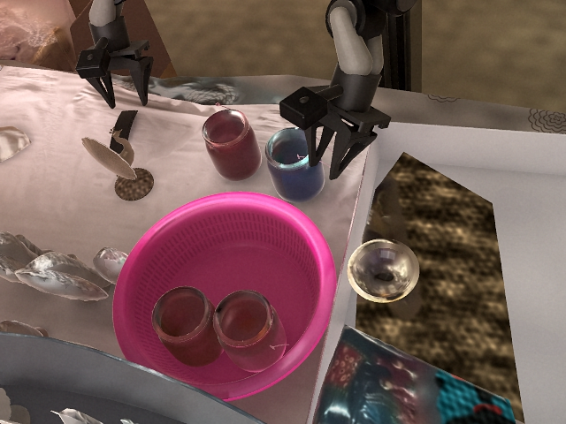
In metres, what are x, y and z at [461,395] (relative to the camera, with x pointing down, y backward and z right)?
(0.203, -0.679, 0.197)

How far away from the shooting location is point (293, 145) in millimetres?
977

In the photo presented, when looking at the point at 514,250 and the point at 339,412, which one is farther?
the point at 514,250

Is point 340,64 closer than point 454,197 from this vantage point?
Yes

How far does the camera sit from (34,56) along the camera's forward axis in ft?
4.536

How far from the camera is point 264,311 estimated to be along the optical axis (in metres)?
0.847

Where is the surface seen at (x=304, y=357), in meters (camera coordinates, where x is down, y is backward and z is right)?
(0.178, -0.752, 0.027)

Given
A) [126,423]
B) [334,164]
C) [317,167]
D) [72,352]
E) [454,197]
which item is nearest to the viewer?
[126,423]

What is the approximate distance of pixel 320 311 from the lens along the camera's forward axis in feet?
2.545

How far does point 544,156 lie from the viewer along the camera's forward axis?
892 mm

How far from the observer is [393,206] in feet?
2.804

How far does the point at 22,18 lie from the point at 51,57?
0.127 metres

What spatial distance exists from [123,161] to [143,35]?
0.855 meters

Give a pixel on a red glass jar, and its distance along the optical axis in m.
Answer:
(191,337), 0.780 m

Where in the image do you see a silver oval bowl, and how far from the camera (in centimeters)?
[381,259], 78.4 centimeters

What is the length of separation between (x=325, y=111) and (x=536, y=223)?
382 millimetres

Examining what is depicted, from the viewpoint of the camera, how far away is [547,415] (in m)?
0.741

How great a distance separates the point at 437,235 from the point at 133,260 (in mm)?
423

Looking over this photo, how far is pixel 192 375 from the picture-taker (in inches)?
33.14
